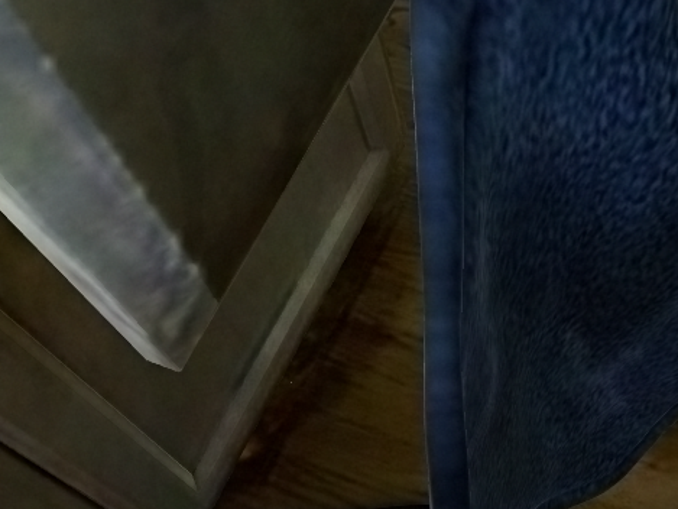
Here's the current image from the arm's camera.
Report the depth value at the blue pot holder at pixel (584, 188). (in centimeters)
16.9 cm

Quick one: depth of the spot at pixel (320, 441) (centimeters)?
97.2 cm

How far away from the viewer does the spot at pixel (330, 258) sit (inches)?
34.9 in

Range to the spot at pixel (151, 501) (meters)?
0.717 m

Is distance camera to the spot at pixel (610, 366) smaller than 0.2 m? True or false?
False

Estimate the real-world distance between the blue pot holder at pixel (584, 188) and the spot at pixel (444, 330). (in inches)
2.3 in

